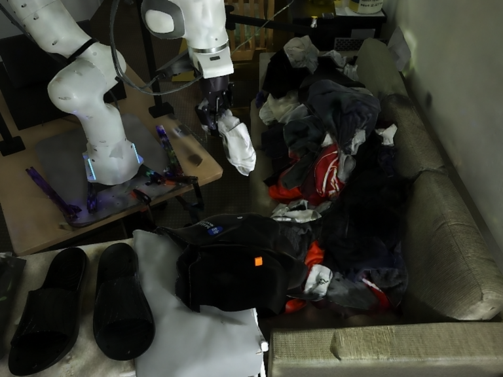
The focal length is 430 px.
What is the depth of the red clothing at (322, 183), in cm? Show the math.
Physical size ~ 22.3 cm
Opposite edges: (310, 203), (339, 159)
Size in pixels = sqrt((339 - 310)**2 + (203 - 159)**2) = 53 px
Distance from the camera = focal length * physical size / size in pixels = 430 * 22.3 / 53 = 180.9 cm
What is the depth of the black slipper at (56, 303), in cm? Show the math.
Physical size ~ 29.0 cm
Opposite edges: (32, 374), (76, 247)
Size in pixels = sqrt((76 - 32)**2 + (374 - 247)**2) = 134 px
Distance from the camera = focal length * physical size / size in pixels = 430 * 29.0 / 134 = 93.1 cm
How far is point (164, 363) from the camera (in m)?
0.80
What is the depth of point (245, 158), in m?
1.05
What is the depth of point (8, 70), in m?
1.63
